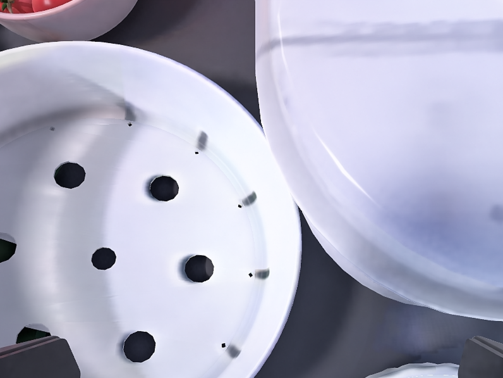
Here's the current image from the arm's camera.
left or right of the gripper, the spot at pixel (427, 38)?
That's right.
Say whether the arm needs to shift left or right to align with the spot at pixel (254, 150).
Left, judging by the image.
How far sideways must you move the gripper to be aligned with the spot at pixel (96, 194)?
Just about 11.5 cm left.
